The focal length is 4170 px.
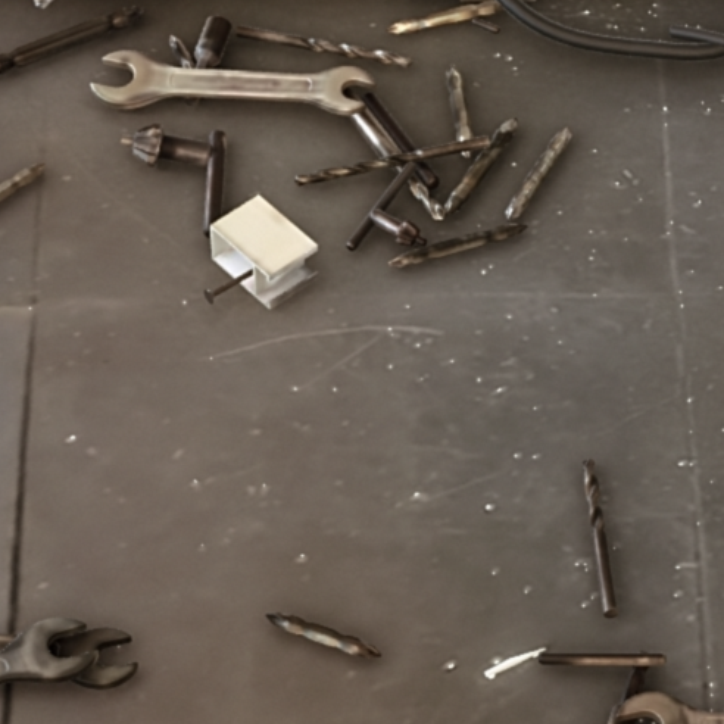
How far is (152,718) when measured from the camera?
1.759m

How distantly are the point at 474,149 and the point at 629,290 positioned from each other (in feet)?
0.341

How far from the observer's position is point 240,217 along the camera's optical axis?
191.7 centimetres

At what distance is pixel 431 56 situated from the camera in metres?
2.017

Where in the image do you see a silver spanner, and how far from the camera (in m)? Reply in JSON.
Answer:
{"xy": [331, 99], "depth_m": 1.978}

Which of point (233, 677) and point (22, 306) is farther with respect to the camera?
point (22, 306)

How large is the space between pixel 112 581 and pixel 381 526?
12.1 centimetres

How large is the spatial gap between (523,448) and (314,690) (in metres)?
0.162

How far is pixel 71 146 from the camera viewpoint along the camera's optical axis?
1980mm

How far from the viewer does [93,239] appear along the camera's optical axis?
6.367ft

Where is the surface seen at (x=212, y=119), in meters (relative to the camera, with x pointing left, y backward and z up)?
(0.071, -1.990, 0.116)

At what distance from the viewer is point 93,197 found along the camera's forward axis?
6.423ft

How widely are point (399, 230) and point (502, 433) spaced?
0.123 m

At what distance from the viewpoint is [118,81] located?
2.008 m

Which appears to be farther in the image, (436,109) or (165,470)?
(436,109)

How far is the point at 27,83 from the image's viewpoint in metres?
2.008

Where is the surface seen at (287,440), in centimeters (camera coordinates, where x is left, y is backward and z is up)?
(3.3, -185.9, -3.5)
